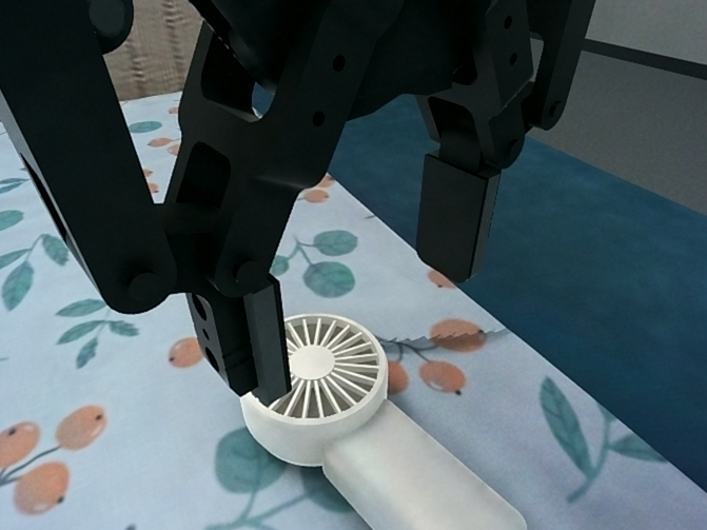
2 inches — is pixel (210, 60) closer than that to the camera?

No

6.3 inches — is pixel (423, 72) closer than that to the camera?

Yes

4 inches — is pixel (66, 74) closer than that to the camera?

Yes

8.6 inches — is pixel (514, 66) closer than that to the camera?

Yes

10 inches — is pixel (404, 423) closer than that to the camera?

Yes

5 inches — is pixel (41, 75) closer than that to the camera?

Yes

